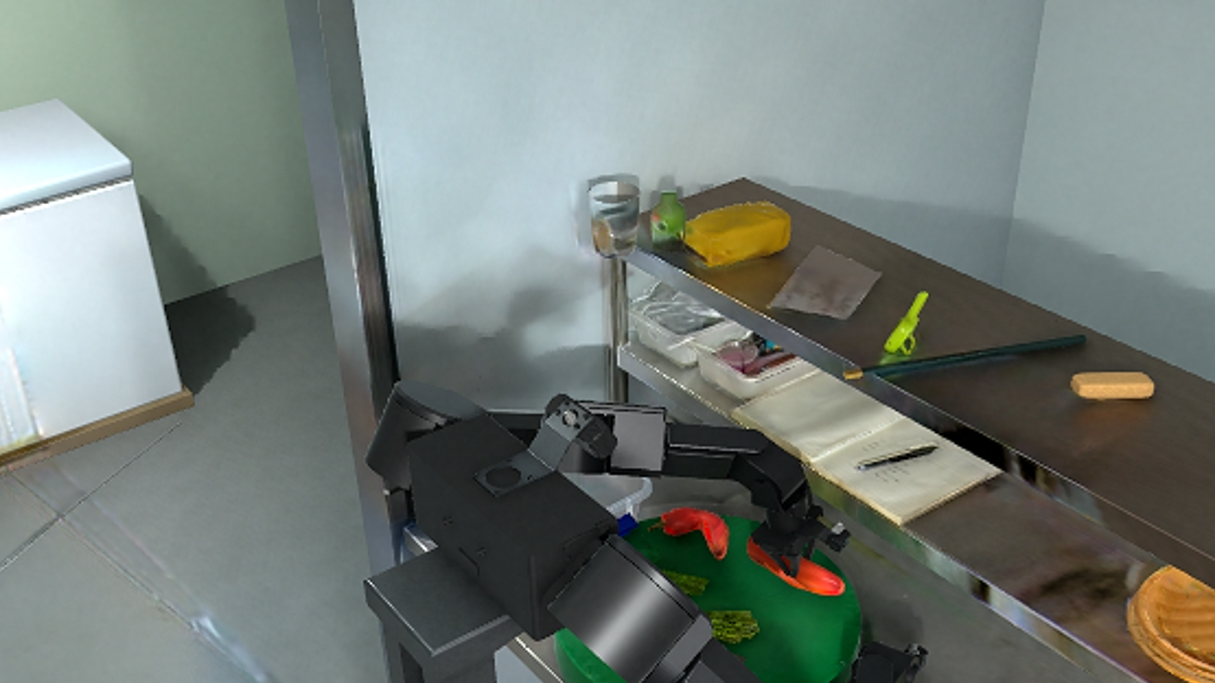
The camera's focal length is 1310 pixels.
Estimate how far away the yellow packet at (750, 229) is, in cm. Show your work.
Real size ≈ 17.8 cm
Edge pixels: (683, 247), (789, 220)
Size in pixels = √((789 - 683)² + (247 - 220)²) = 109 px
Depth = focal length · real size / size in pixels = 1310 · 17.8 / 109 = 213.9 cm
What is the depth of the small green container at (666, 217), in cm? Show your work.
Real size ≈ 10.5 cm
Edge pixels: (668, 190), (668, 253)
Size in pixels = 253 - 190 = 63 px
Depth = focal length · real size / size in pixels = 1310 · 10.5 / 63 = 218.3 cm
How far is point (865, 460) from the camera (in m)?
2.029
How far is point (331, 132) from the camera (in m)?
1.955
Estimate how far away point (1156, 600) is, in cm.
168.1
